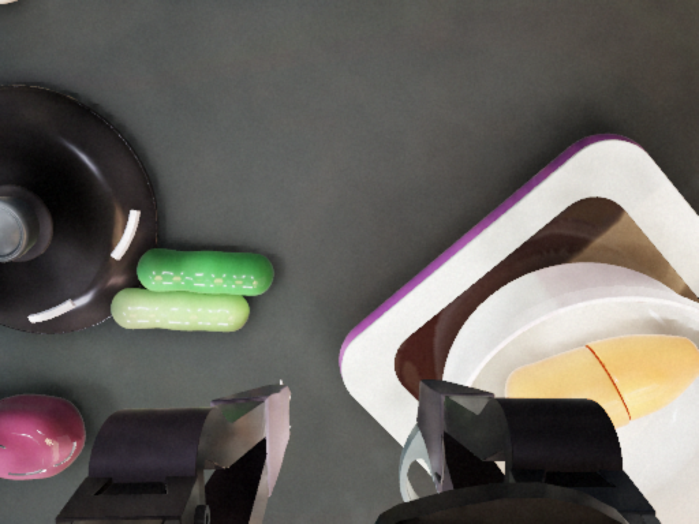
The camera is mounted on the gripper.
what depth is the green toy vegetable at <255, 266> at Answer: 31 cm
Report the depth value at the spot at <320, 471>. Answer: 35 cm
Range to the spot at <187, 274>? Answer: 30 cm
